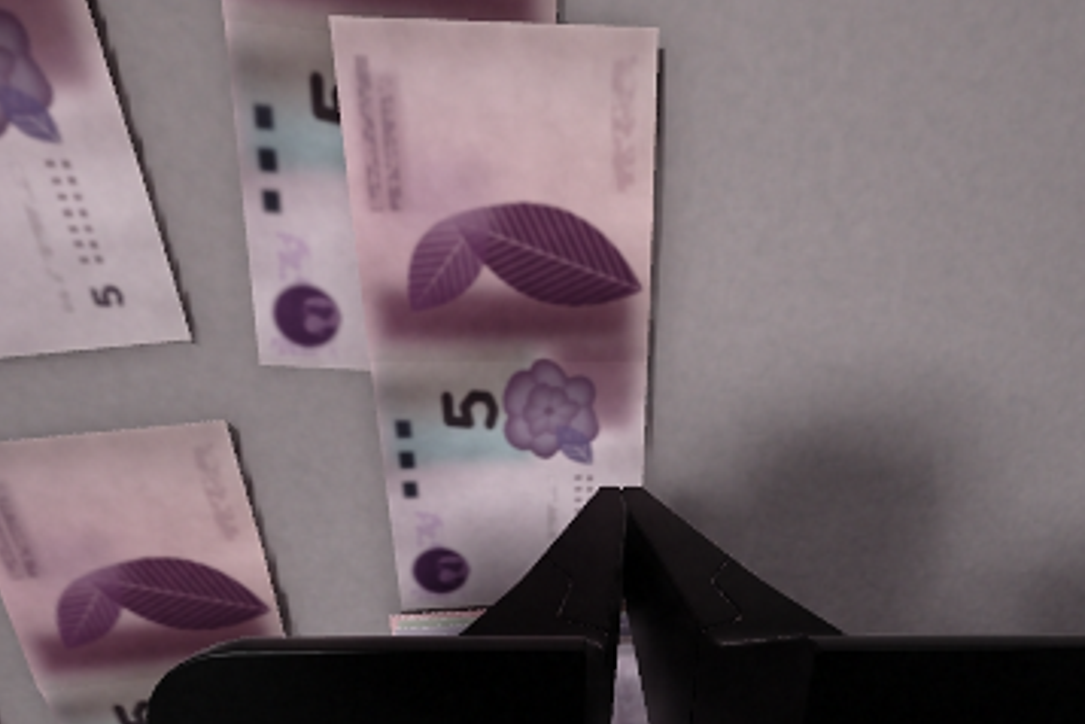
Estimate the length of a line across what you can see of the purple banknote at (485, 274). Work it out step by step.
Physical size ~ 13.5 cm
Endpoints: (476, 605), (493, 21)
Size in the image = sqrt((493 - 476)**2 + (605 - 21)**2) = 584 px
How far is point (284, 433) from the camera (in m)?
0.131
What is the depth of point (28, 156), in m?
0.109
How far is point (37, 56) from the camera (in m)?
0.104
